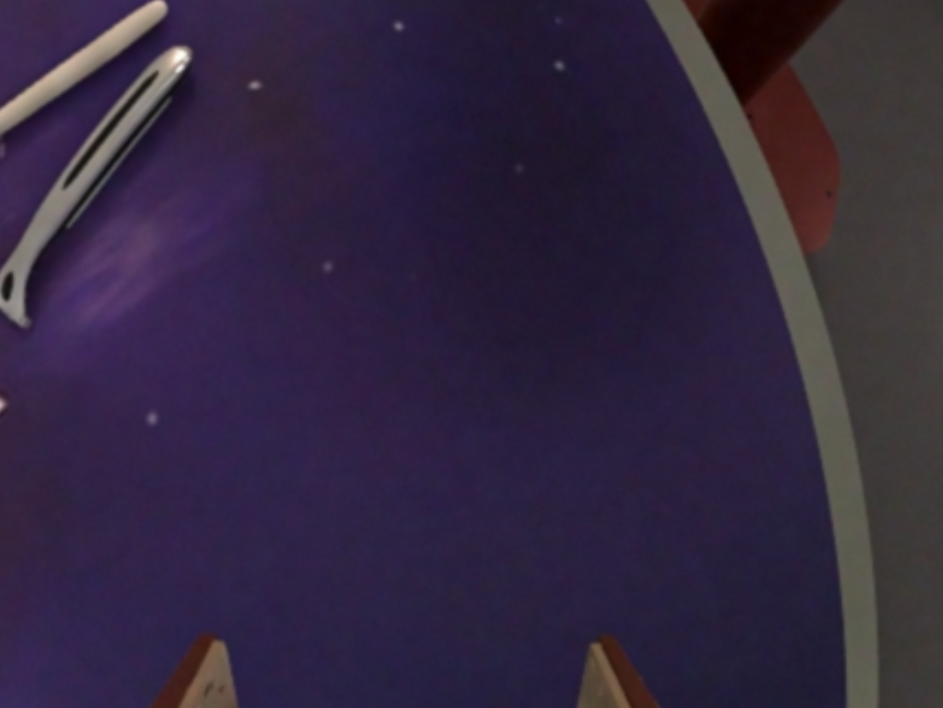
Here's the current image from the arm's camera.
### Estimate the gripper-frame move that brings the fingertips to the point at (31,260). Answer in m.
Left 0.15 m, up 0.09 m, forward 0.09 m.

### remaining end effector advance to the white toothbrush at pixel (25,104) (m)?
About 0.11 m.

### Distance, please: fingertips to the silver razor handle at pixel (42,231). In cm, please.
About 19 cm.

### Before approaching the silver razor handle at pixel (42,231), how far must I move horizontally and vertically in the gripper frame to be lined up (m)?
Left 0.14 m, up 0.10 m.

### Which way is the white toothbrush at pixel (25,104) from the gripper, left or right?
Left.

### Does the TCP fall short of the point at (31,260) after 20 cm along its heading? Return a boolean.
False

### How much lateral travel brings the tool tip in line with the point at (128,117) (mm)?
Left 109 mm.

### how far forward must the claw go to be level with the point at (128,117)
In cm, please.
About 10 cm.

